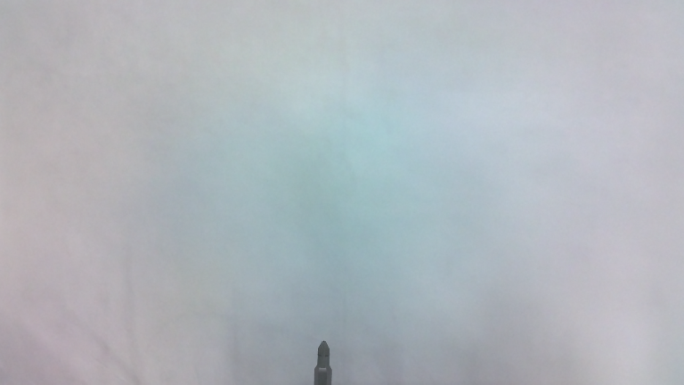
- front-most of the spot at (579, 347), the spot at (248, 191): spot at (579, 347)
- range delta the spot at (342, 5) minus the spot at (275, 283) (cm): -4.2
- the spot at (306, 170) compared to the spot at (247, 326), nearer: spot at (306, 170)
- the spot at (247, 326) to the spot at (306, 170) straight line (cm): 7.2
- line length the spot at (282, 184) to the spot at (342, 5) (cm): 6.2
